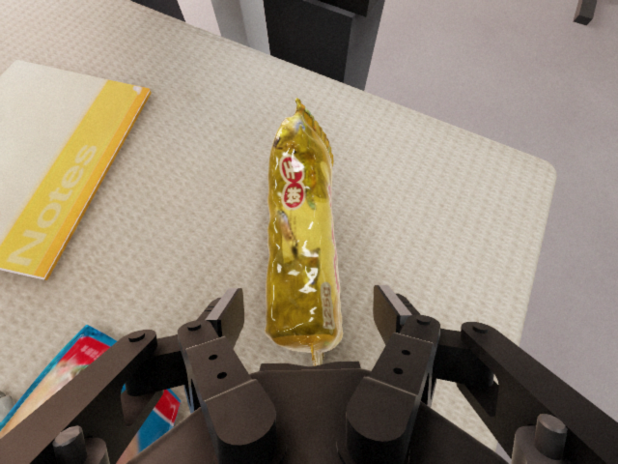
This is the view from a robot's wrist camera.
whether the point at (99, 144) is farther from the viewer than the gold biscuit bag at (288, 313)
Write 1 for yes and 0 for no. 1
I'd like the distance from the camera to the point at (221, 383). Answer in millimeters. 67 mm.
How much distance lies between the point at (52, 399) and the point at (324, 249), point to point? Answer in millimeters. 134 mm.
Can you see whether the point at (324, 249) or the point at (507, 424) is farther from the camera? The point at (324, 249).
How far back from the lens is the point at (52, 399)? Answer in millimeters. 70 mm.
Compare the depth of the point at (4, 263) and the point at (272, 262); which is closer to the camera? The point at (272, 262).
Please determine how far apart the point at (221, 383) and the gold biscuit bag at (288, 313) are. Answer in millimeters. 91 mm.
